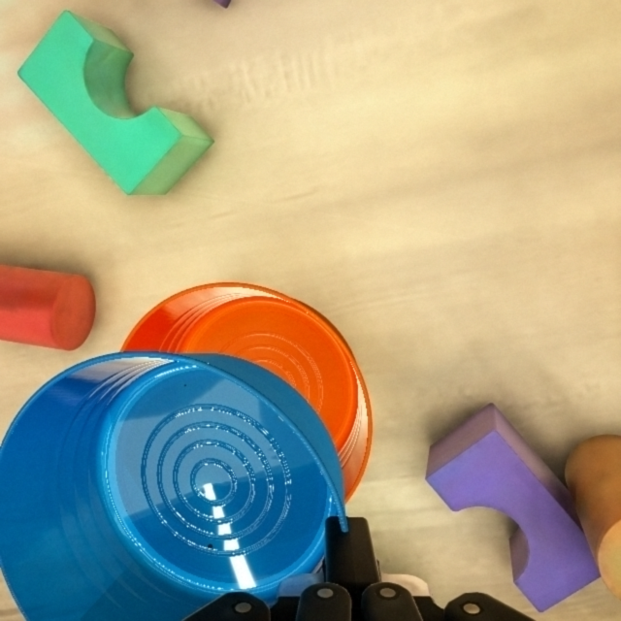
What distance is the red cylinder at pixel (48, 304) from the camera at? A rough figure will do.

Estimated at 32 centimetres.

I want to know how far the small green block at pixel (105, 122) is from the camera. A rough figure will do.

Around 30 centimetres.

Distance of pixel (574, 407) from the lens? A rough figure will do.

Maybe 31 centimetres.

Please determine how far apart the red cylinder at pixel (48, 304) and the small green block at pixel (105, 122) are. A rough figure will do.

Just about 9 centimetres.

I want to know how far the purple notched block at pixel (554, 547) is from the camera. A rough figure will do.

Close to 28 centimetres.

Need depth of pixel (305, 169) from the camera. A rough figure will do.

Depth: 32 centimetres.

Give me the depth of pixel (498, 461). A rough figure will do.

Approximately 28 centimetres.

